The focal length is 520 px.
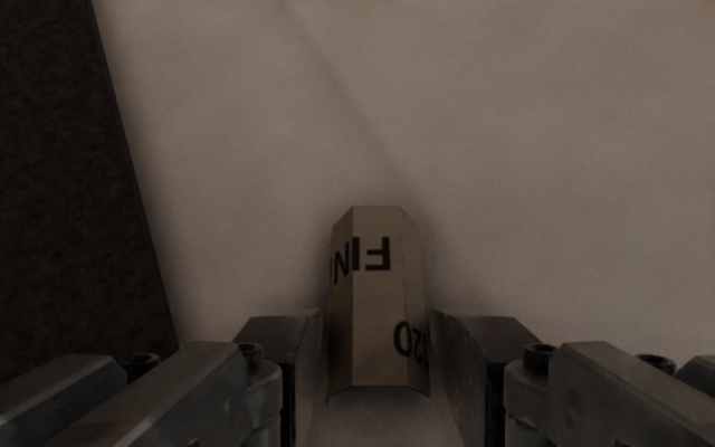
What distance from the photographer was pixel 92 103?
16.7 cm

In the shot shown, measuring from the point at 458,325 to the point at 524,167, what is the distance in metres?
0.084

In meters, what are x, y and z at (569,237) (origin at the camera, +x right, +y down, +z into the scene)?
(0.062, 0.004, 0.152)

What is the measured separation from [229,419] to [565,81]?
0.170 meters

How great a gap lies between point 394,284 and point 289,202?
53 millimetres

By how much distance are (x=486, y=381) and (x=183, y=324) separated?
3.52 inches

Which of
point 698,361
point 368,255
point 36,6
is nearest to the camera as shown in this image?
point 698,361

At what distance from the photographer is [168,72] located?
18.5cm

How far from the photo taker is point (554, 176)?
0.163 metres

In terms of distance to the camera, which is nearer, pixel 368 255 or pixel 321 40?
pixel 368 255

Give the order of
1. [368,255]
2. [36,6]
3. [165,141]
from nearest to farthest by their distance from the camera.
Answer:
[368,255], [165,141], [36,6]

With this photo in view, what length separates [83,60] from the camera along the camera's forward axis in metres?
0.176

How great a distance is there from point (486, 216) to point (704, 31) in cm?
12.4

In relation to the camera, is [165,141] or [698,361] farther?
[165,141]

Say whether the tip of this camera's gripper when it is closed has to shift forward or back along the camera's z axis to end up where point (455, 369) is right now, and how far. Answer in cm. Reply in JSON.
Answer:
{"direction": "back", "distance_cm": 3.6}

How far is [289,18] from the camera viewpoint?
19.9 cm

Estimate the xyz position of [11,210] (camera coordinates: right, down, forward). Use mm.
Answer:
(-98, -4, 146)

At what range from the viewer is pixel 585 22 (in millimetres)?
199

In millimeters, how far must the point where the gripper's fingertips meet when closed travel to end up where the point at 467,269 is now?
30

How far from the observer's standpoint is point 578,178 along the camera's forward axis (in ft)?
0.535

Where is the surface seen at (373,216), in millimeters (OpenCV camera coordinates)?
(4, -2, 127)

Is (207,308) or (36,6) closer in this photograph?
(207,308)

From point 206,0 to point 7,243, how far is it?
0.387 feet

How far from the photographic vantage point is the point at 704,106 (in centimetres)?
17.8

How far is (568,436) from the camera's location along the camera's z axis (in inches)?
2.31

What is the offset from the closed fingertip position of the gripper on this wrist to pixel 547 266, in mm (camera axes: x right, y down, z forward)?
(49, -13, 10)

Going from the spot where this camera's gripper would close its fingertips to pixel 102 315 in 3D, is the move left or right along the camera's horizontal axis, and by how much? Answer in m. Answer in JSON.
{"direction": "left", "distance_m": 0.069}
